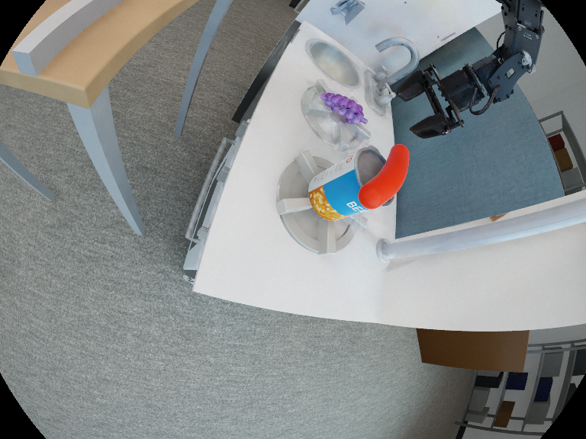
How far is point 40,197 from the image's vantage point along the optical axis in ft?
1.307

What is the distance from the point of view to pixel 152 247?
0.592 metres

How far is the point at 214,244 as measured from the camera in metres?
0.217

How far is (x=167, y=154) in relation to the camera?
0.665 metres

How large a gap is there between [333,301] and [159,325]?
567 mm

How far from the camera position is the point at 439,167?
0.358 m

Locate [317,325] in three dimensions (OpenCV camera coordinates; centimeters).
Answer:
(9.7, 41.5, 82.5)

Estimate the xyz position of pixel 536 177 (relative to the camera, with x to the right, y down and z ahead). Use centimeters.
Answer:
(34.6, -6.0, 18.7)

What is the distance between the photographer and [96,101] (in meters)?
0.099

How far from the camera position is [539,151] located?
182 millimetres

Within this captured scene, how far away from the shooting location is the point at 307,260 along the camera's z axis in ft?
0.883

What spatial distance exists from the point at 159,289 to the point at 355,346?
84.2 centimetres

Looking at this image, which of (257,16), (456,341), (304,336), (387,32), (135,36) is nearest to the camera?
(135,36)

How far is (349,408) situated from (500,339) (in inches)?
33.59

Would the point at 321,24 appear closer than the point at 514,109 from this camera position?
No

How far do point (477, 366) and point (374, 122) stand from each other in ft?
4.737

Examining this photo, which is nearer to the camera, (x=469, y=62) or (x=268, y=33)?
(x=469, y=62)
